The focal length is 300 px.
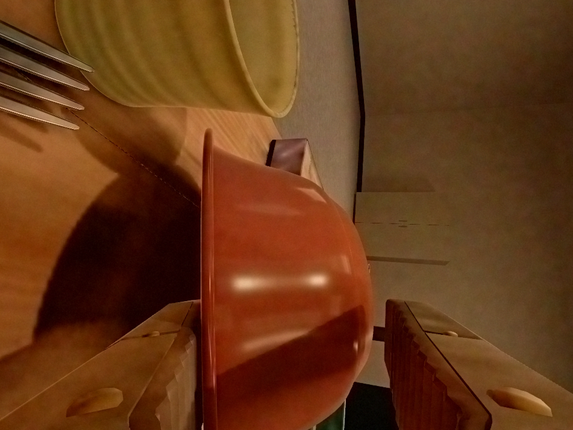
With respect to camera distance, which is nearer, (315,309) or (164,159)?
(315,309)

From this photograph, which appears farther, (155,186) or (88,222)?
(155,186)

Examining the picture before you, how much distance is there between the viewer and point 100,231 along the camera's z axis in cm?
14.2

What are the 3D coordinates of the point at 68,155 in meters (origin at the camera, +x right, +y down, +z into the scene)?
(-0.090, -0.025, 0.127)

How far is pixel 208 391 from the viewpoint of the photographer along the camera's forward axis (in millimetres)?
76

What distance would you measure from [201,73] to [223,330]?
3.44 inches

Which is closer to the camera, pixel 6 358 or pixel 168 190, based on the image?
pixel 6 358

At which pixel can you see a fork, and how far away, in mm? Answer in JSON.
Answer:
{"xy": [49, 52], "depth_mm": 103}

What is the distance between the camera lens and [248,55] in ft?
0.53

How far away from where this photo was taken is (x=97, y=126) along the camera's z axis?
0.454 feet

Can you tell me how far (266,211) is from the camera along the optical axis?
109 millimetres

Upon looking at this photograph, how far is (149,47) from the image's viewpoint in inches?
4.28

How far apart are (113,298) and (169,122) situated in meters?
0.10

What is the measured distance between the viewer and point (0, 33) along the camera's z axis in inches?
3.75

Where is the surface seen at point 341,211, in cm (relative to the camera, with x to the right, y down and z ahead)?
(2.6, -0.2, 14.3)

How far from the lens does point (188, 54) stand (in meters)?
0.10

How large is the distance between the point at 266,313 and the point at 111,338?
10.0 cm

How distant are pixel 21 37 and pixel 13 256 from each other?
0.07 m

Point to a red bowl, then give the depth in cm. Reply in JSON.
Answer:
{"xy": [267, 234], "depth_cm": 10.4}
